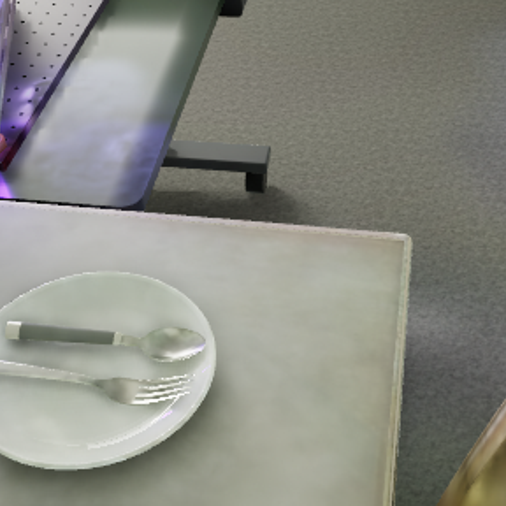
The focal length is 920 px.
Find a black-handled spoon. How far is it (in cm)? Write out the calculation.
Location: (166, 345)
Endpoints: (5, 338), (205, 345)
Span in pixels = sqrt((205 - 5)^2 + (345 - 338)^2) = 200 px
True span ≈ 16.2 cm
Depth = focal length * true span / span in pixels = 920 * 16.2 / 200 = 74.5 cm
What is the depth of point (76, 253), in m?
0.843
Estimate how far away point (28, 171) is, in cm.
98.2
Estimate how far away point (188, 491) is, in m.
0.651
